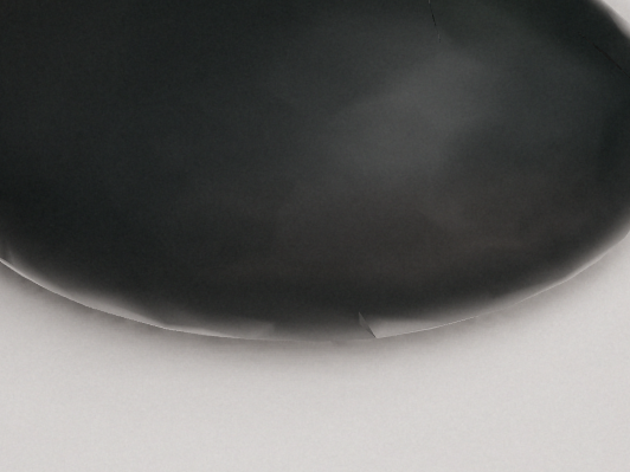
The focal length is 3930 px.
1. Is it more than 20 centimeters from the camera to pixel (444, 116)?
Yes
2. the depth at the mouse at (304, 118) (centimetres)?
48.4 centimeters
3. How far off is pixel (127, 233) from whoever took this picture (centimetres)?
49.0 centimeters
